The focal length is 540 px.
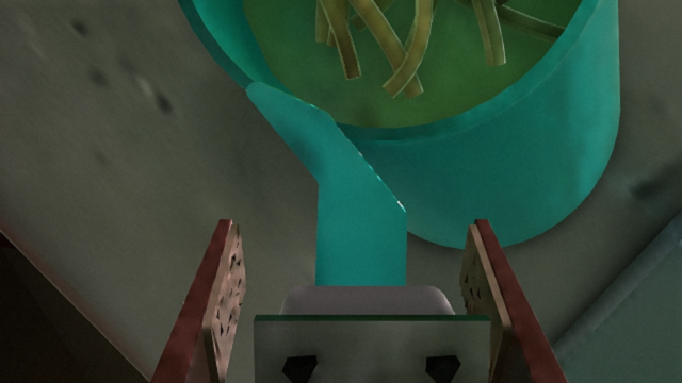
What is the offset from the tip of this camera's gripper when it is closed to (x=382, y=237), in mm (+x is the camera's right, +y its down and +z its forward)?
(10, -3, 21)

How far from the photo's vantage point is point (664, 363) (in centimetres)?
30.2

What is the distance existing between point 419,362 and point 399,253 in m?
0.118

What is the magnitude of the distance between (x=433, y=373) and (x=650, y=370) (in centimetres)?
30.2

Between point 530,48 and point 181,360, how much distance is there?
0.498 feet

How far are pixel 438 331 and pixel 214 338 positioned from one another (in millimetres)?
75

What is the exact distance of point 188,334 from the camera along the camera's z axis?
0.117 meters

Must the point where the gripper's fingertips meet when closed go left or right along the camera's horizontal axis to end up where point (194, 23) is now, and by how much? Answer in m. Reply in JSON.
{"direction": "left", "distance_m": 0.049}

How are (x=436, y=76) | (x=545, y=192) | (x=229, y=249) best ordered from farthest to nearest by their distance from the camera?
(x=545, y=192), (x=436, y=76), (x=229, y=249)

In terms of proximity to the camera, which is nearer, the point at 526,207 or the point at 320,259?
the point at 320,259

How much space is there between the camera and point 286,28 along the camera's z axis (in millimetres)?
190

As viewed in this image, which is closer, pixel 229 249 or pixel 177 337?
pixel 177 337

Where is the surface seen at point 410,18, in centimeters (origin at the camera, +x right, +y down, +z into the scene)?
(2.4, -5.9, 18.5)

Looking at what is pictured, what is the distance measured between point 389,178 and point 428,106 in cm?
3.3

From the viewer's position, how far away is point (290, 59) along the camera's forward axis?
0.631 feet

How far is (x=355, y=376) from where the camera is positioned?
0.063 meters

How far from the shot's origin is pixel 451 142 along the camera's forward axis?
0.184 meters

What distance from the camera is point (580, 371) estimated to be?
0.303 meters

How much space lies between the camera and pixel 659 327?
29.8 centimetres

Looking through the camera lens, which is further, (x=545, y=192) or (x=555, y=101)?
(x=545, y=192)

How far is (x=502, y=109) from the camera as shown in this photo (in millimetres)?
173

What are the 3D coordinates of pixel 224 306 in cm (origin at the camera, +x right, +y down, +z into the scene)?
(-2.8, 2.8, 13.2)

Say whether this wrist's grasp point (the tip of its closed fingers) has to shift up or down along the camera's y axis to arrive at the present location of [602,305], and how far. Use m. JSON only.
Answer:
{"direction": "down", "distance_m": 0.046}

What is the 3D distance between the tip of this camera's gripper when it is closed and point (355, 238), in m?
0.021

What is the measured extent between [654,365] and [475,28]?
230 mm

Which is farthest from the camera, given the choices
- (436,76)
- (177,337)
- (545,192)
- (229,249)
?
(545,192)

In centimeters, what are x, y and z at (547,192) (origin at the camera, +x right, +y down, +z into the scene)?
(9.7, 0.0, 25.5)
